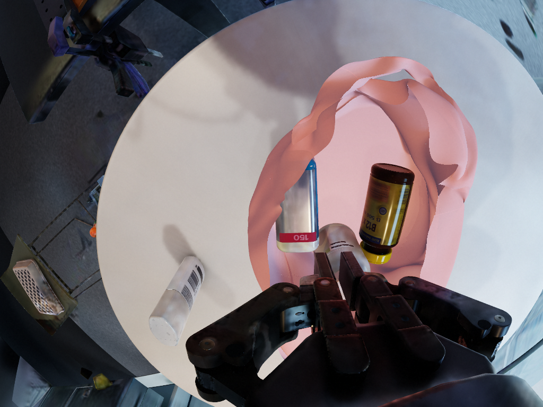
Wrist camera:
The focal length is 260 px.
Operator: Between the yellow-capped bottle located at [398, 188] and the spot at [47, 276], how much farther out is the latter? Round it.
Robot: 24 inches.
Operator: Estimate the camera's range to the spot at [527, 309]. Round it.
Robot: 15 inches.
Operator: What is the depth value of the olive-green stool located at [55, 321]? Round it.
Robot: 38 inches.
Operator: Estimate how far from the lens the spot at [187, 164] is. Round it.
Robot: 11 inches.
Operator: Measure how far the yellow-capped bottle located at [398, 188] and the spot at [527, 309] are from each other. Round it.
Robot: 22 inches.
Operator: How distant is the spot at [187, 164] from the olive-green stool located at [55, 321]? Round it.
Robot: 55 inches.
